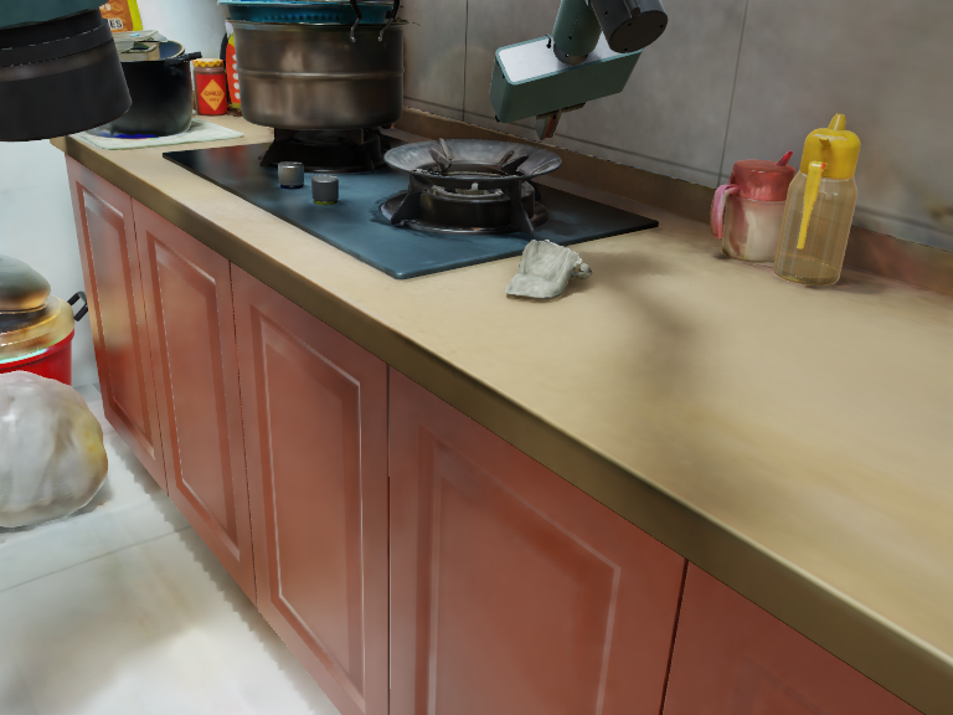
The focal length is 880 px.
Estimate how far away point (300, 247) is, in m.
1.10
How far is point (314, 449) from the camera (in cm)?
115.4
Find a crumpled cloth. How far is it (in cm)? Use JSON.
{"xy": [530, 282], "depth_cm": 97.0}
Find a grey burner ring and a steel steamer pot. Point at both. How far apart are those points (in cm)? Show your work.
Grey burner ring: pixel (537, 161), depth ~ 126.1 cm
Steel steamer pot: pixel (349, 61), depth ~ 134.3 cm
Offset across the image ~ 33.0 cm
Depth offset = 134.3 - 126.1 = 8.2 cm
Straight-line distance = sqrt(offset across the image**2 + depth offset**2) = sqrt(33.0**2 + 8.2**2) = 34.0 cm
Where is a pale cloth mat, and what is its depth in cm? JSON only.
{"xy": [191, 134], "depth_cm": 170.1}
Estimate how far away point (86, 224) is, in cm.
182.8
